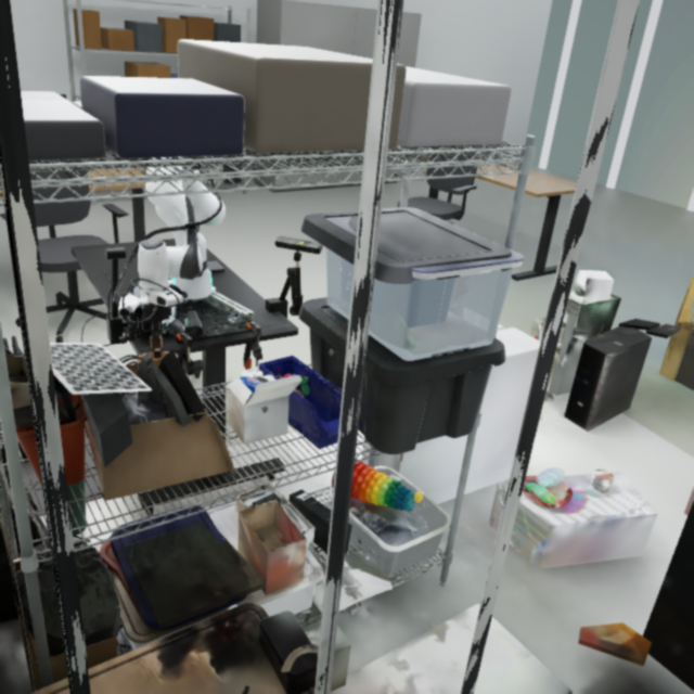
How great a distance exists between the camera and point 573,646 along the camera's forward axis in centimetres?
234.7

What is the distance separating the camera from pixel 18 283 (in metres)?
0.69

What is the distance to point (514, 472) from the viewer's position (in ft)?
4.63

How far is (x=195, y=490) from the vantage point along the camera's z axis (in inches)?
108.96

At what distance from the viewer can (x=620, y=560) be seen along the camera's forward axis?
2756 mm

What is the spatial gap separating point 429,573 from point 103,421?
4.968 ft

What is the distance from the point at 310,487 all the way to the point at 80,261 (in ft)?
4.69

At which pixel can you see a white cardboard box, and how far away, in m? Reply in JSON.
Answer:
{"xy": [242, 420], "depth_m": 1.946}

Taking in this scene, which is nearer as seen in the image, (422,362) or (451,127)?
(451,127)

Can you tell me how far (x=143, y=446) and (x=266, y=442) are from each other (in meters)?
1.61

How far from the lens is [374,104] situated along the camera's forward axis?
855mm

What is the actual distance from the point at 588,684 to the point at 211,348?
1.67 meters

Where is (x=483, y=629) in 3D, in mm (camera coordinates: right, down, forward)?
(320, 664, 1620)

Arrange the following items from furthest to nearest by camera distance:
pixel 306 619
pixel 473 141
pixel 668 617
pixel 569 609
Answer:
pixel 569 609 > pixel 668 617 > pixel 473 141 > pixel 306 619

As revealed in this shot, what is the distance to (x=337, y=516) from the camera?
113.2 cm

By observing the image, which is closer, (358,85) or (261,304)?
(358,85)

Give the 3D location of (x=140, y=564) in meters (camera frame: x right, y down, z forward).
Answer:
(-0.595, 0.626, 1.986)

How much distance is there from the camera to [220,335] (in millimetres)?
2493

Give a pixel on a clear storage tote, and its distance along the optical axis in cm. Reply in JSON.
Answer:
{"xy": [437, 313], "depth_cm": 181.5}
